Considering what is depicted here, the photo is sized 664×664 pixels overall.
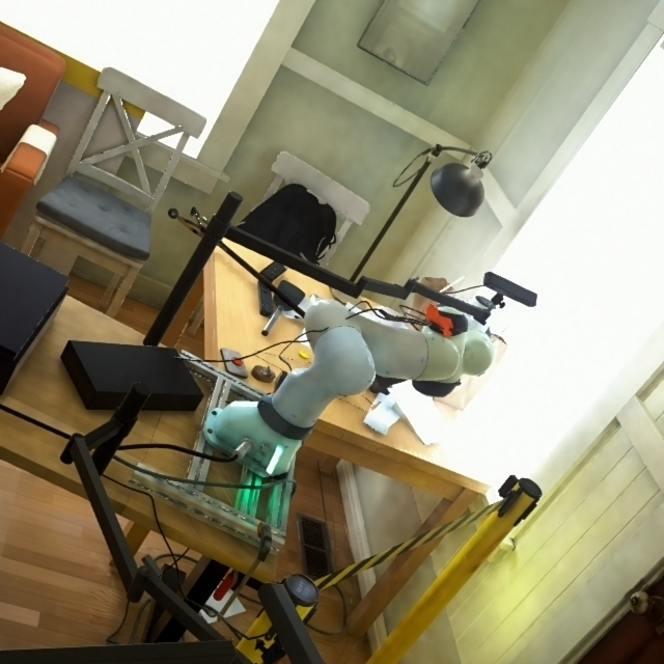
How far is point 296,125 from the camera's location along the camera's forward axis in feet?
12.312

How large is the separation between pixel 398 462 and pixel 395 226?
64.02 inches

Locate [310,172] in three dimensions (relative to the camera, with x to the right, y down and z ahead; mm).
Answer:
(-86, -647, 3761)

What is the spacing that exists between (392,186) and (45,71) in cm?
147.0

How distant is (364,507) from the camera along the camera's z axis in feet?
11.519

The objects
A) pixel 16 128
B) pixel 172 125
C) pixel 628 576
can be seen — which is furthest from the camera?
pixel 172 125

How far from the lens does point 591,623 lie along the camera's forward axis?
7.287 feet

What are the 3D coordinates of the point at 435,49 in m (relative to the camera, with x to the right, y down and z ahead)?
(0.407, -1.115, 3.650)

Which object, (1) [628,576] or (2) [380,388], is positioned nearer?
(1) [628,576]

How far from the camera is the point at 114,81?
347.2 centimetres

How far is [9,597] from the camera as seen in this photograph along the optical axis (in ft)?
8.112

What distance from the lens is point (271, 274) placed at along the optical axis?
120.62 inches

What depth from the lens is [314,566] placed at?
10.613ft

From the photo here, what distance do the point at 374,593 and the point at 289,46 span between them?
6.723 feet

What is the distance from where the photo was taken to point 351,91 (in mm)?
3692

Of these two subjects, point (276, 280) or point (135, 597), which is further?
point (276, 280)

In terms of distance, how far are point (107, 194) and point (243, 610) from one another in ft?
5.471
